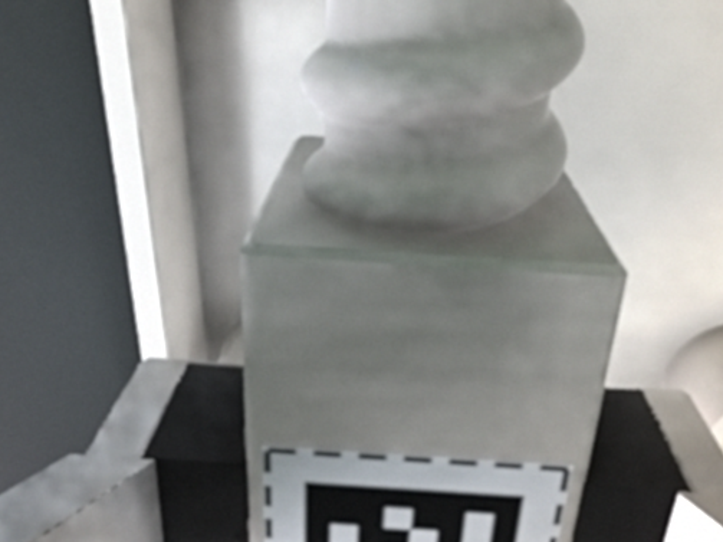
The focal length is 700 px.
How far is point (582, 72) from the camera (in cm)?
14.6
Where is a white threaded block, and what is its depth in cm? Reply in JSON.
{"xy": [489, 298], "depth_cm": 5.5}
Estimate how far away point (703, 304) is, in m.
0.166
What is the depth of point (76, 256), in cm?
17.6
